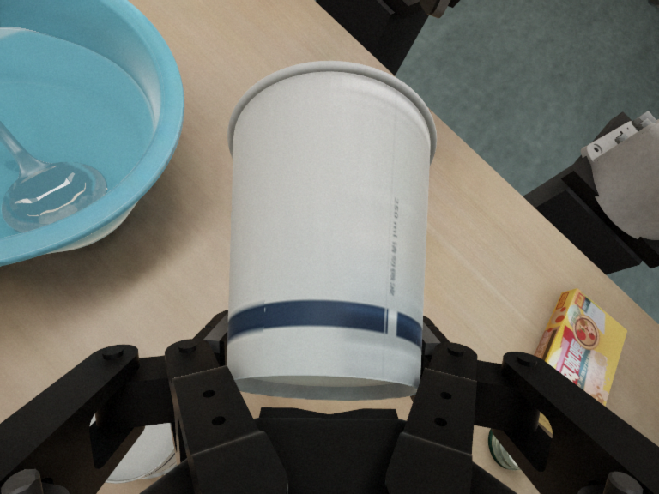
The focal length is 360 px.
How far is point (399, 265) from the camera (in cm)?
9.5
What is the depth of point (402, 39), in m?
0.65
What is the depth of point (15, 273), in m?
0.28
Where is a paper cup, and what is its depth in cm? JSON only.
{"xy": [333, 203], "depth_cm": 9.4}
